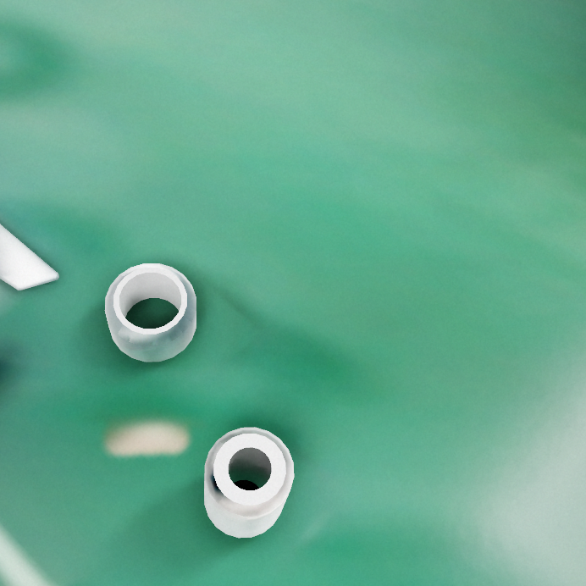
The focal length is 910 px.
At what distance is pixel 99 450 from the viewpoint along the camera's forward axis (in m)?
0.338

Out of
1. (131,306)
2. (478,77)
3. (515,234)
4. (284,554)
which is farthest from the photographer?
(478,77)

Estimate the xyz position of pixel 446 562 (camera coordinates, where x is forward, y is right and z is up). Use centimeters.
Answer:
(33.3, 5.6, -9.8)

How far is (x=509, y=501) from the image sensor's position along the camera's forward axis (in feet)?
1.128

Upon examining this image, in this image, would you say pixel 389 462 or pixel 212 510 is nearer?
pixel 212 510

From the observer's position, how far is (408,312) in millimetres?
372

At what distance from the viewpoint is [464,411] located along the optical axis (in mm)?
357

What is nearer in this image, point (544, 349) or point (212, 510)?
point (212, 510)

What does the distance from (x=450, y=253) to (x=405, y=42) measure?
0.366 ft

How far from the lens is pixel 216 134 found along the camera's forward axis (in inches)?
15.69

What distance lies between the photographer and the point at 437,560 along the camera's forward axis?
333mm

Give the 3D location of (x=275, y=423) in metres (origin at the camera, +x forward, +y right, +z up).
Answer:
(0.348, -0.007, -0.050)

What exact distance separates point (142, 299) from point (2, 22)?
6.02 inches

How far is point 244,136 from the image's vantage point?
0.399 metres

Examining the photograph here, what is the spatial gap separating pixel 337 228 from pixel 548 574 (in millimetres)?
159

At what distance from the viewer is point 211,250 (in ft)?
1.231

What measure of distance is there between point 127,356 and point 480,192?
0.168 metres
